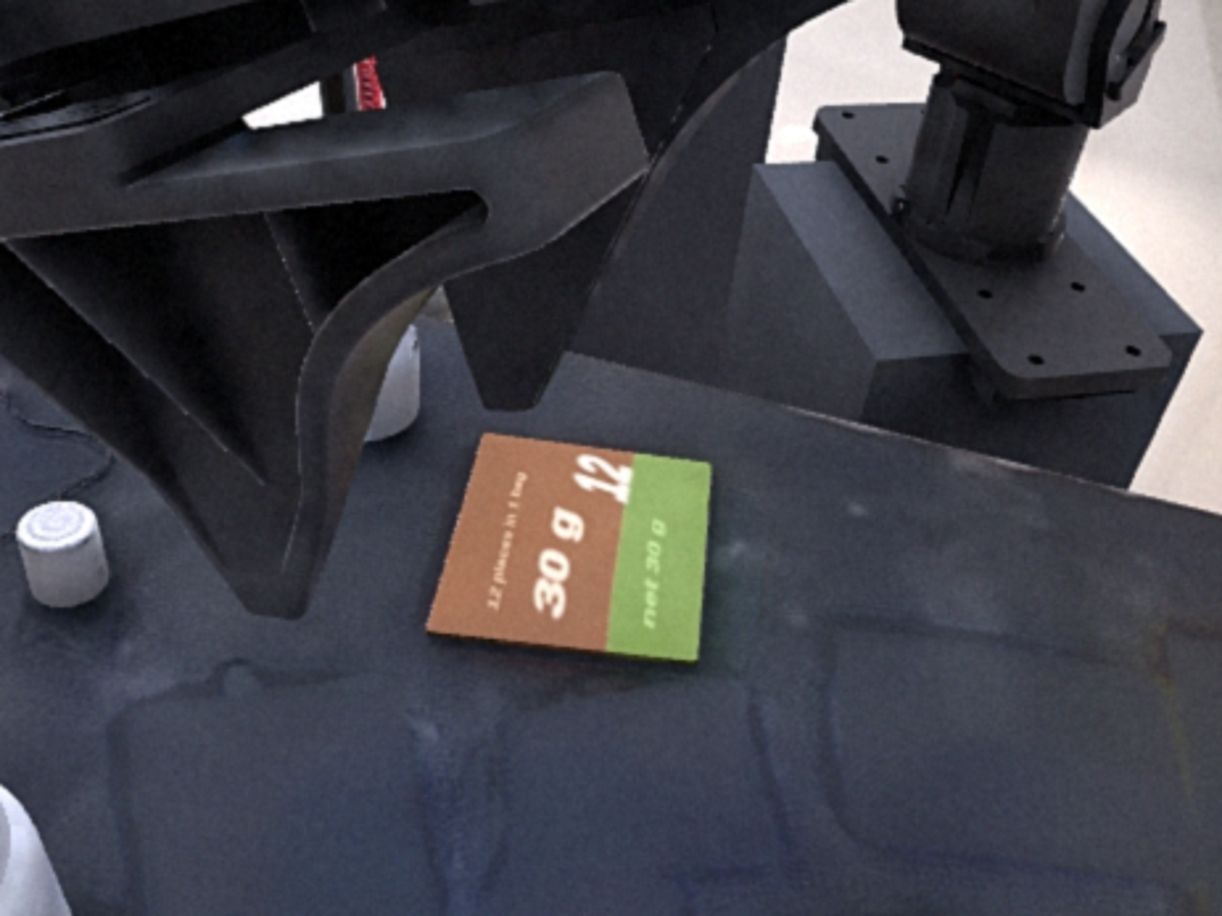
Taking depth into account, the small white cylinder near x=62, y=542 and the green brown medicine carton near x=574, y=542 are 13.4 cm apart.
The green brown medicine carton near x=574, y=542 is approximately 7.2 cm in width.
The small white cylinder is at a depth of 32.1 cm.
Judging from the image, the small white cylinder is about 2.7 cm long.
